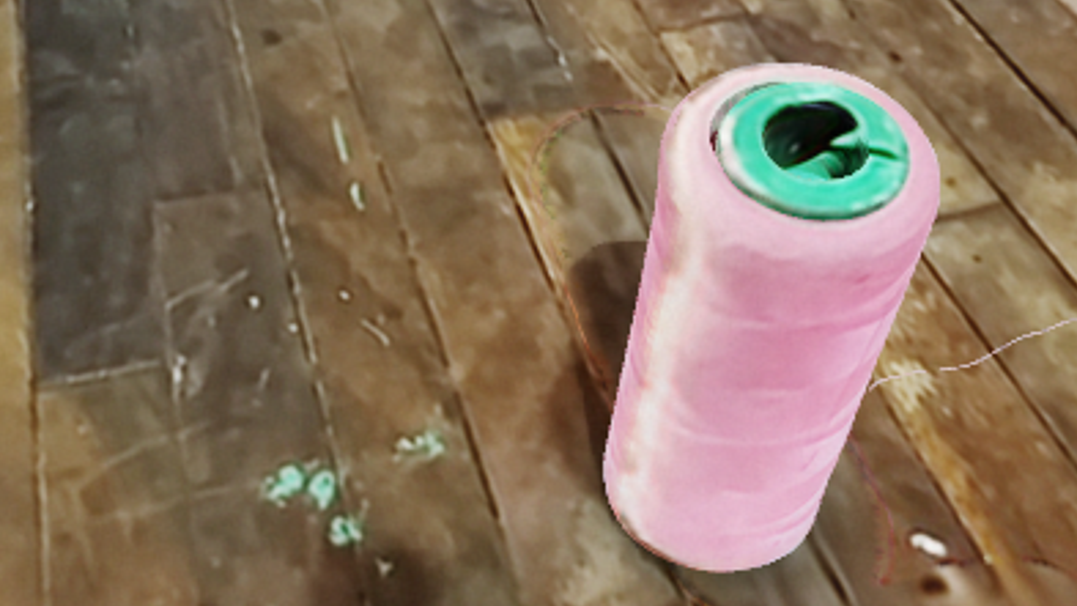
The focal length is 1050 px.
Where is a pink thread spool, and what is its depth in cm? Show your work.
Location: (796, 344)
Endpoints: (638, 296), (884, 340)
Apparent span = √((884 - 638)² + (340 - 296)²) = 250 px
Physical span ≈ 4.4 cm
Distance from the camera = focal length · physical span / apparent span = 1050 · 4.4 / 250 = 18.5 cm
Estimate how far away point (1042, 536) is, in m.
0.250
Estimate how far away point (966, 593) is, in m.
0.242
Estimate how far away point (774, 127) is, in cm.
17.3
